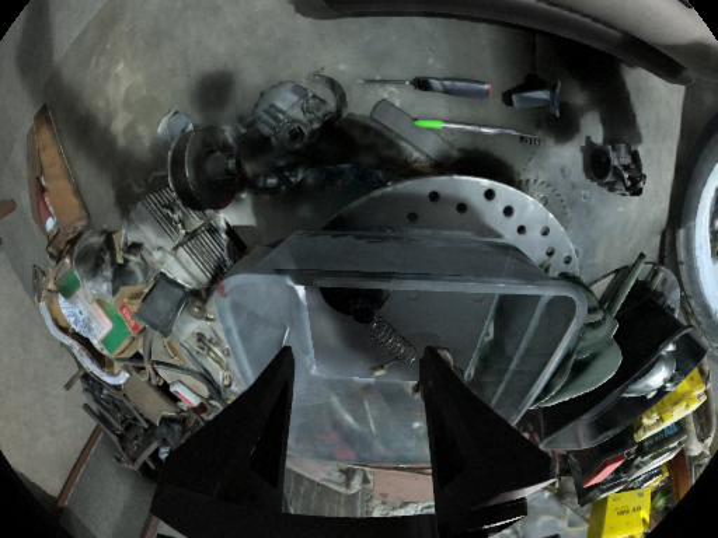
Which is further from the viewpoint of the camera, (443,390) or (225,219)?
(225,219)

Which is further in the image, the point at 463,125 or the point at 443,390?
the point at 463,125

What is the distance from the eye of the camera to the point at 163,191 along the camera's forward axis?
13.19 inches

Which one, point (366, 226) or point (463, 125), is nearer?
point (366, 226)

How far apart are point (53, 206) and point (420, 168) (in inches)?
28.72

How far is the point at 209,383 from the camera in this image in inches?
14.02

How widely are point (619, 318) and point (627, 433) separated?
0.893 ft

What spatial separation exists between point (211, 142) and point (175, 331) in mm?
256

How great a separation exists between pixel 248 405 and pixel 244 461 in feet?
0.06

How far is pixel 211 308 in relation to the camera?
330mm

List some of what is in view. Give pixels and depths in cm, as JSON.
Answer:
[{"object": "dark engine component", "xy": [269, 182], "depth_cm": 35.1}, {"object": "toothbrush", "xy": [434, 123], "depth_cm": 32.6}]

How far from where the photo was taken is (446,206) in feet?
0.50

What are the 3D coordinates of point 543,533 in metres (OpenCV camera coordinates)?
(0.404, 0.580, 0.359)

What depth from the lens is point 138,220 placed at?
0.31 meters

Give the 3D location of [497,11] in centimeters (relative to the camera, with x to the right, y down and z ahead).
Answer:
(13.3, -24.7, 18.1)

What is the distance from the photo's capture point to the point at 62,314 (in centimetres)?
37.3

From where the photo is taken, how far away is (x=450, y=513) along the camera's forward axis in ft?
0.25

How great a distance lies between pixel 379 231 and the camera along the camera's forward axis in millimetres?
166
